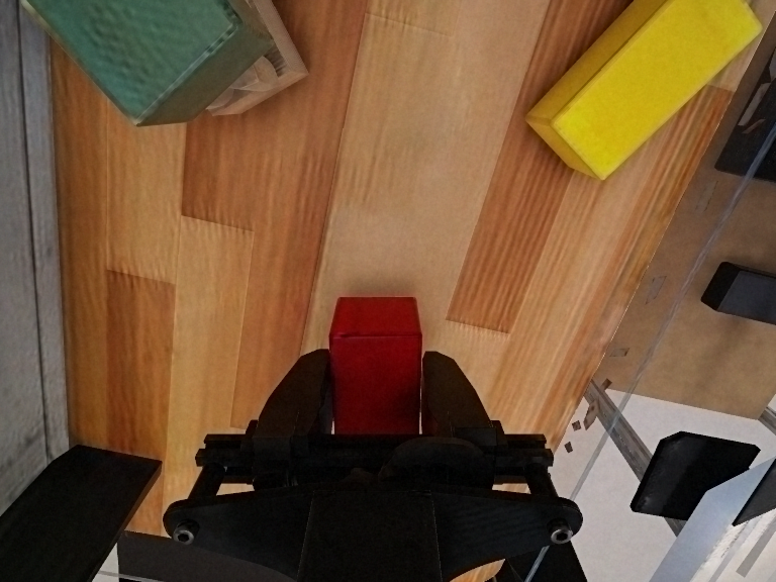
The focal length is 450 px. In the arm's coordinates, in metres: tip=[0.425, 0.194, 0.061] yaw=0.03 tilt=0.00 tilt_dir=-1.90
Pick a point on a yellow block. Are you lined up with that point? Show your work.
Yellow block: at (658, 49)
Spot straight below the gripper: (379, 325)
Offset right in the image ≈ 0.084 m
Offset up in the image ≈ 0.109 m
Image right, in the arm's axes = (cos(yaw), sin(yaw)) = (cos(0.03), sin(0.03)) = (1.000, 0.030)
Image up, in the arm's axes = (-sin(yaw), cos(yaw)) = (-0.030, 1.000)
Move = offset right * image right + offset up * image up = 0.084 * (1.000, 0.030) + 0.109 * (-0.030, 1.000) = (0.081, 0.112) m
New position = tip + move = (0.425, 0.194) + (0.081, 0.112) = (0.506, 0.306) m
Distance to move = sqrt(0.081^2 + 0.112^2) = 0.138 m
Lined up (within 0.02 m)? 0.138 >= 0.02, so no
